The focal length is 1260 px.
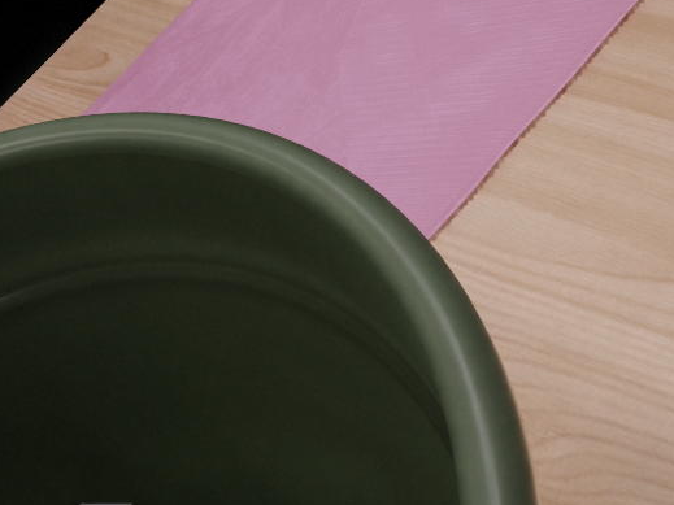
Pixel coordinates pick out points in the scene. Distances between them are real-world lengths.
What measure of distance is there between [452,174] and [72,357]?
0.23 metres

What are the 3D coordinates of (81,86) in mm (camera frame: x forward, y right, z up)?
(627, -126, 82)

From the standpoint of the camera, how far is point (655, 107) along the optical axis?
1.530ft

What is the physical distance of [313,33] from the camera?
1.883ft

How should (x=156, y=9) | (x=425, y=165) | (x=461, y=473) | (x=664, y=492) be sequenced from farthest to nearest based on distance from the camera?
(x=156, y=9) > (x=425, y=165) > (x=664, y=492) > (x=461, y=473)

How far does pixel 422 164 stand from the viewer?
49.3cm

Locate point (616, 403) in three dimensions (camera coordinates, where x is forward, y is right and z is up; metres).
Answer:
(0.394, 0.088, -0.047)

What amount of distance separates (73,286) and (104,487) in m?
0.07

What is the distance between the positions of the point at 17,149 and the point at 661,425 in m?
0.22

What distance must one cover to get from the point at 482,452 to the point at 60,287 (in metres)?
0.14

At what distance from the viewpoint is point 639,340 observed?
0.41 meters

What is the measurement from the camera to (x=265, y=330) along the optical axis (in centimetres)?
26.3

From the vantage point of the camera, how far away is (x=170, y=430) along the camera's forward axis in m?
0.31

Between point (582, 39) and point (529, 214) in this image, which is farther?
point (582, 39)

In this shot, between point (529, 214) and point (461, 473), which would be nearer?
point (461, 473)

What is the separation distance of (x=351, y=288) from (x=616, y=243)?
0.763 feet

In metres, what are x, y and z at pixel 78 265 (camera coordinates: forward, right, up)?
(0.271, -0.056, -0.003)

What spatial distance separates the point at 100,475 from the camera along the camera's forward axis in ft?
1.04

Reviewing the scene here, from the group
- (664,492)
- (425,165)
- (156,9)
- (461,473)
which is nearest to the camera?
(461,473)

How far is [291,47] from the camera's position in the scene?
574 mm

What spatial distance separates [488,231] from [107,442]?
0.643ft

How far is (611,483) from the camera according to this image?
14.85 inches
